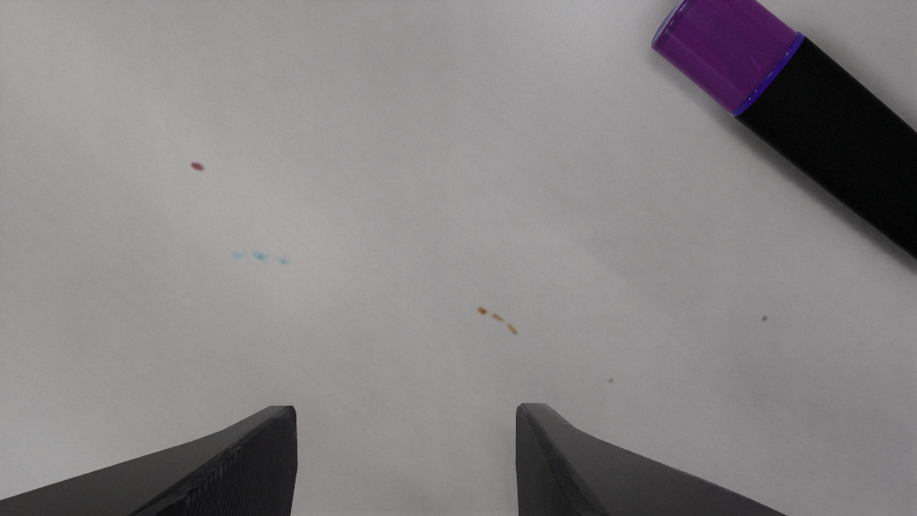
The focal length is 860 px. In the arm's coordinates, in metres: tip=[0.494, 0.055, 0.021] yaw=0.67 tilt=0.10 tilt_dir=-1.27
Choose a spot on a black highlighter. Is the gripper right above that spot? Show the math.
Black highlighter: pixel (815, 92)
Spot straight below the gripper: (437, 369)
Error right in the image ≈ 0.101 m
Error up in the image ≈ 0.079 m
Image right, in the arm's axes = (cos(yaw), sin(yaw)) = (cos(0.67), sin(0.67)) = (0.784, 0.621)
Image up, in the arm's axes = (-sin(yaw), cos(yaw)) = (-0.621, 0.784)
Move = error right × image right + error up × image up = 0.101 × (0.784, 0.621) + 0.079 × (-0.621, 0.784) = (0.030, 0.125) m
Goal = tip + move = (0.494, 0.055) + (0.030, 0.125) = (0.524, 0.180) m
Length of the move = √(0.030² + 0.125²) = 0.129 m
Lined up (within 0.02 m)? 0.129 ≥ 0.02, so no
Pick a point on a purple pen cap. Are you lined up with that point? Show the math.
Purple pen cap: pixel (720, 35)
Spot straight below the gripper: (437, 369)
Error right in the image ≈ 0.075 m
Error up in the image ≈ 0.093 m
Image right, in the arm's axes = (cos(yaw), sin(yaw)) = (cos(0.67), sin(0.67)) = (0.784, 0.621)
Image up, in the arm's axes = (-sin(yaw), cos(yaw)) = (-0.621, 0.784)
Move = error right × image right + error up × image up = 0.075 × (0.784, 0.621) + 0.093 × (-0.621, 0.784) = (0.001, 0.119) m
Goal = tip + move = (0.494, 0.055) + (0.001, 0.119) = (0.495, 0.174) m
Length of the move = √(0.001² + 0.119²) = 0.119 m
Lined up (within 0.02 m)? 0.119 ≥ 0.02, so no
